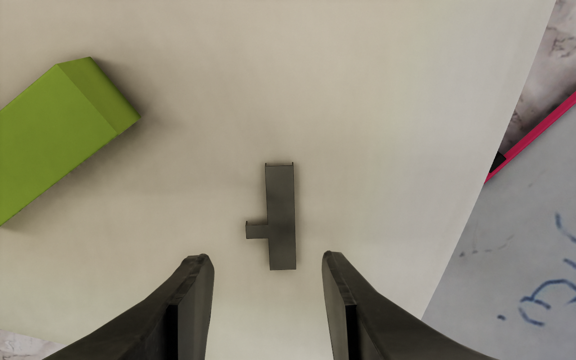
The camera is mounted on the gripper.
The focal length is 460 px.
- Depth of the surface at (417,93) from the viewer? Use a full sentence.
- The camera's distance to the surface at (417,93) comes out to 6.5 in.
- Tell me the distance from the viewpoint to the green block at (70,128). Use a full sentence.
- The green block at (70,128) sits 5.6 in from the camera.
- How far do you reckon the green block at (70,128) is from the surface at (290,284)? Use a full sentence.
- The distance separating the green block at (70,128) and the surface at (290,284) is roughly 4.1 in.
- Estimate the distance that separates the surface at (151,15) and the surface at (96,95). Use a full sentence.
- The Euclidean distance from the surface at (151,15) to the surface at (96,95) measures 1.3 in.
